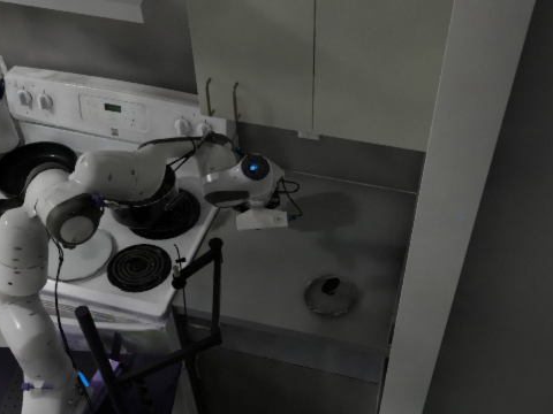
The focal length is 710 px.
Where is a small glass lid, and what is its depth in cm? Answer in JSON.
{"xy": [322, 301], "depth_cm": 200.0}
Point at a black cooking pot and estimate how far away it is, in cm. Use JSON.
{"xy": [153, 219], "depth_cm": 215.8}
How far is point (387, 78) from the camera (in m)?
1.653
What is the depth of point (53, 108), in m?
2.283
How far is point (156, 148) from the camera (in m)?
1.621
